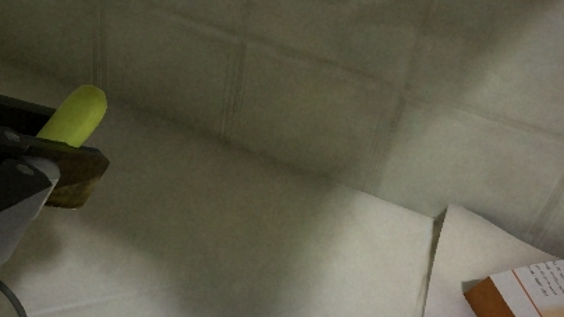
Input: How far does the spot at pixel column 421, row 210 lie from the point of view of this shot?
(1) 464 millimetres
(2) 684 millimetres
(3) 1008 millimetres
(4) 315 millimetres
Output: (1) 464 millimetres
Input: Check which of the spot at pixel column 463, row 0 and the spot at pixel column 163, row 135 is farther from the camera.
(1) the spot at pixel column 163, row 135
(2) the spot at pixel column 463, row 0
Output: (1) the spot at pixel column 163, row 135
Input: Camera distance of the spot at pixel column 353, row 277?
(1) 218 millimetres
(2) 116 millimetres
(3) 412 millimetres
Output: (3) 412 millimetres
Input: Guess how far the spot at pixel column 210, row 192 is from the lens.
(1) 445 millimetres
(2) 803 millimetres
(3) 1446 millimetres
Output: (1) 445 millimetres
Input: Depth of the spot at pixel column 236, row 31 from the viewer?
(1) 102 millimetres
(2) 432 millimetres
(3) 889 millimetres
(4) 210 millimetres
Output: (2) 432 millimetres
